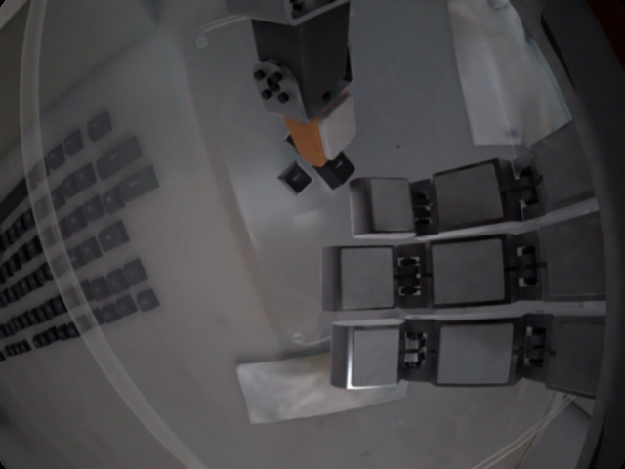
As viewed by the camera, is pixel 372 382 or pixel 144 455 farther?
pixel 144 455

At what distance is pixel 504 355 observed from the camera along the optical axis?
0.082 m

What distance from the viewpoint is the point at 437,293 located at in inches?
4.17

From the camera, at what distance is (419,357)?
0.358 ft

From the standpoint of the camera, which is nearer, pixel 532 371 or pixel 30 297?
pixel 532 371

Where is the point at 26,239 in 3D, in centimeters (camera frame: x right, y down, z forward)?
(-27.2, 0.5, 14.8)

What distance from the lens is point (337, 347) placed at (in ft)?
0.351

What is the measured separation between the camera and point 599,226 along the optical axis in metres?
0.052

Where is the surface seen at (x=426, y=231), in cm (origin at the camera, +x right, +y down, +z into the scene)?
(6.0, -0.2, 13.3)

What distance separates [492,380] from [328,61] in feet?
0.463

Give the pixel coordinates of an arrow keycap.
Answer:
(290, 176)

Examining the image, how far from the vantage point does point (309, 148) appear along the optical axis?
4.48 inches

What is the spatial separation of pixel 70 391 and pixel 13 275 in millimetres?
150

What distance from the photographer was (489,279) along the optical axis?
0.094m

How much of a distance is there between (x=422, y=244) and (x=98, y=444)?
466 mm

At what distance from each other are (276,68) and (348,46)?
0.035 m

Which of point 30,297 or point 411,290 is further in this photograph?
point 30,297

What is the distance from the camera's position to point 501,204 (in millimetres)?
100
